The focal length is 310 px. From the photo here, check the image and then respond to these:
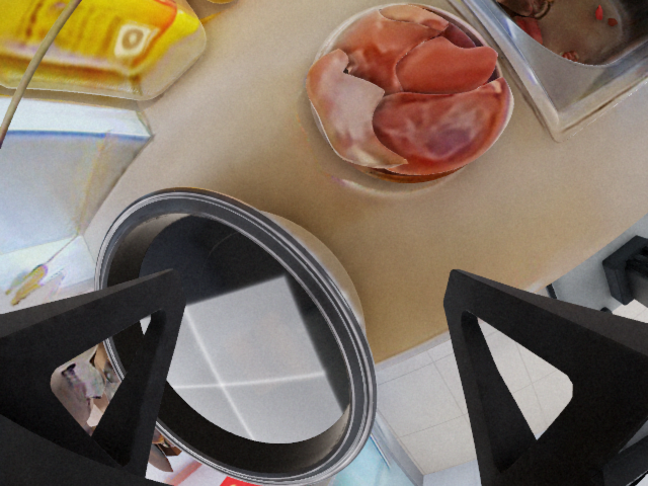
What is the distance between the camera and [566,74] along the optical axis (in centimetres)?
18.3

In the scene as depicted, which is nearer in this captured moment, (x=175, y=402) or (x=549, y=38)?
(x=175, y=402)

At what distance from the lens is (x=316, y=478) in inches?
7.53

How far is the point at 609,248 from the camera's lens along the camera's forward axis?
62.2cm

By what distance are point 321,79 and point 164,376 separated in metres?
0.21

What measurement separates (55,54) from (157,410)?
0.883ft

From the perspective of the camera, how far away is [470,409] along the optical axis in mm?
74

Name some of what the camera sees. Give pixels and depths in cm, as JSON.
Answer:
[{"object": "long thin rod", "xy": [36, 62], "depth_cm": 9.3}]

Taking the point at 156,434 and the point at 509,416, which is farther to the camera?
the point at 156,434

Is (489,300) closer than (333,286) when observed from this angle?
Yes

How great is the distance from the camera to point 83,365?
347 millimetres

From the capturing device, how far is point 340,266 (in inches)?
9.25

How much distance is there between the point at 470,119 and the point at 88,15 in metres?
0.29

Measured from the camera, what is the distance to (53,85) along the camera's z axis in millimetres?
178

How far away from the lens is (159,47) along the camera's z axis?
221 millimetres

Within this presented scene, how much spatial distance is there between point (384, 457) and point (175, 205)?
1.27 metres

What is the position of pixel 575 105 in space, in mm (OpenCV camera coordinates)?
(211, -115, 185)

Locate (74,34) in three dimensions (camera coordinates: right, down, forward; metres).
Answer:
(-0.193, -0.161, 0.149)
